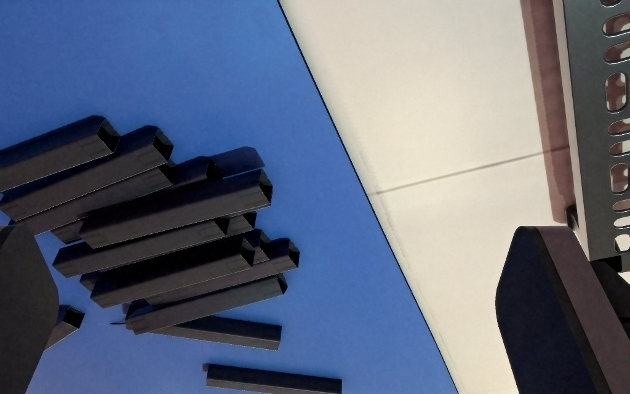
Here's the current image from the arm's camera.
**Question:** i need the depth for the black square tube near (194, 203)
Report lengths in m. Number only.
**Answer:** 0.436

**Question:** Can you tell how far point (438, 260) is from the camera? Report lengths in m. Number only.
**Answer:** 0.546

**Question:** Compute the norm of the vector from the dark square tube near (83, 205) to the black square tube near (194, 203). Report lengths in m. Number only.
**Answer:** 0.109

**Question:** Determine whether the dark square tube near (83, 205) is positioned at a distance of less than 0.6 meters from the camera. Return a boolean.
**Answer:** true

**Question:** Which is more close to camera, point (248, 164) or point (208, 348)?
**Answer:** point (248, 164)

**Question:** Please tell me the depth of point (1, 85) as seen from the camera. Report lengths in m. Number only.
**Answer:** 0.418

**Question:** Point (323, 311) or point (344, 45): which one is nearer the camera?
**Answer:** point (344, 45)

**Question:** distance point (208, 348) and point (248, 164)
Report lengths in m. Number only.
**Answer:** 0.309

